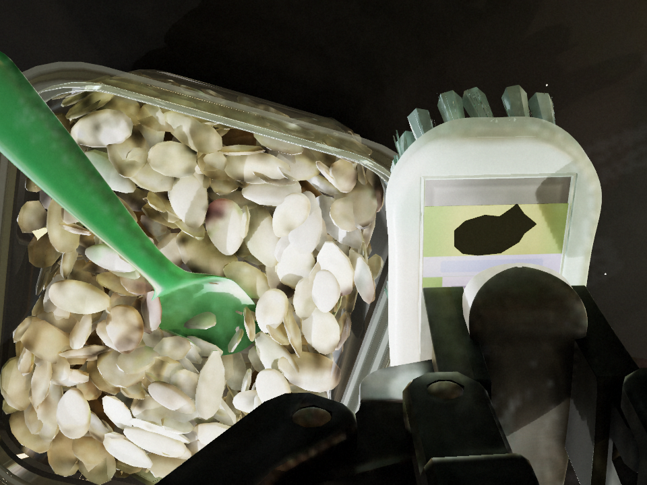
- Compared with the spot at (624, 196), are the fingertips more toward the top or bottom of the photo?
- bottom
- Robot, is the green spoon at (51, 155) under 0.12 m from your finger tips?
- nope
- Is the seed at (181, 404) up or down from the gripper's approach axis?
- down
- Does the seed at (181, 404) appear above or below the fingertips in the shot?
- below
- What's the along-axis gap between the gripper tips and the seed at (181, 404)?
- ~0.14 m
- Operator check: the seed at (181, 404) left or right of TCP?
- left
